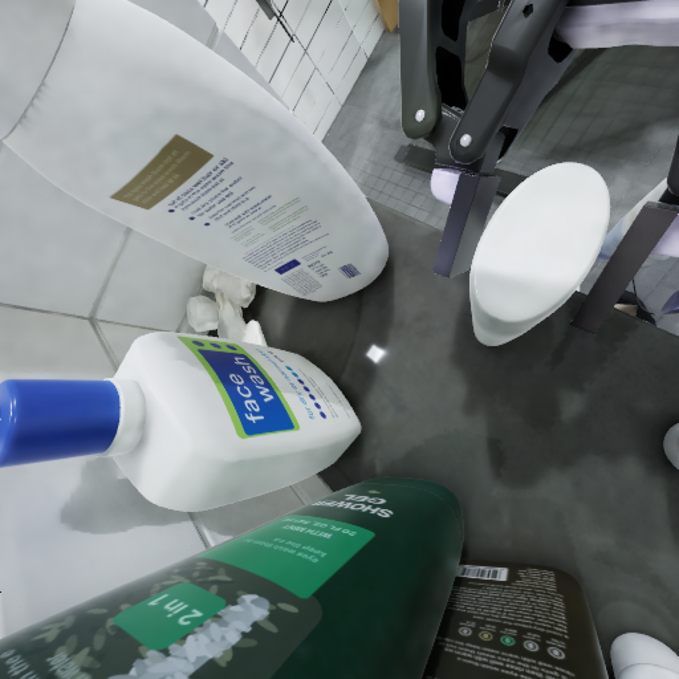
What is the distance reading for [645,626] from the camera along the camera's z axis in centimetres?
14.8

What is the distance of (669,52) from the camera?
0.918 meters

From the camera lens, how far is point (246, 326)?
31.3 centimetres

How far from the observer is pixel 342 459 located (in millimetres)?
241

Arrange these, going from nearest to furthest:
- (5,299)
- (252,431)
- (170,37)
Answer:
(170,37)
(252,431)
(5,299)

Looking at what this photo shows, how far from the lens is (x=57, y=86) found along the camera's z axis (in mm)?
91

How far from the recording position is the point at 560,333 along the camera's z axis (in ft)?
0.593

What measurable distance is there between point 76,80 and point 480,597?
248 mm

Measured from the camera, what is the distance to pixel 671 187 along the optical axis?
0.075 m

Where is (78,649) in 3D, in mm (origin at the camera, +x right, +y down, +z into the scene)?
(-51, 61, 62)

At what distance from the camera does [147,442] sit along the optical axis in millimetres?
133

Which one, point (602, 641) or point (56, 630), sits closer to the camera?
point (56, 630)

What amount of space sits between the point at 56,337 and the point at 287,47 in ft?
5.046

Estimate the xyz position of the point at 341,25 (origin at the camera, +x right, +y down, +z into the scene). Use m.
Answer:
(0.008, -1.317, 1.322)

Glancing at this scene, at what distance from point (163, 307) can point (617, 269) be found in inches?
12.62

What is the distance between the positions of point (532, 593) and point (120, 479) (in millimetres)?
204

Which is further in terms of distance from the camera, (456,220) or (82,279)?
(82,279)
